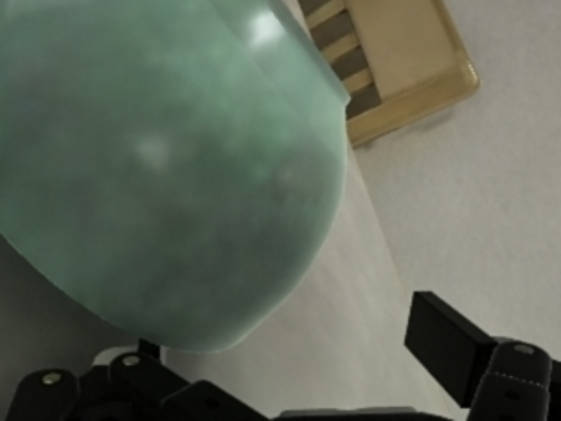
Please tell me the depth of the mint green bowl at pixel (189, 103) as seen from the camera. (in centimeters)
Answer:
about 9.5 cm
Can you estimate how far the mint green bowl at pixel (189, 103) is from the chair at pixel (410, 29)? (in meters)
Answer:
about 0.616 m
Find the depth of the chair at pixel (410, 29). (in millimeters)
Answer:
about 653 mm
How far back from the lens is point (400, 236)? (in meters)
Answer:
about 0.692 m
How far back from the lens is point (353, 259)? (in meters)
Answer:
about 0.411 m
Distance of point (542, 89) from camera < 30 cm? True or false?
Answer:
false
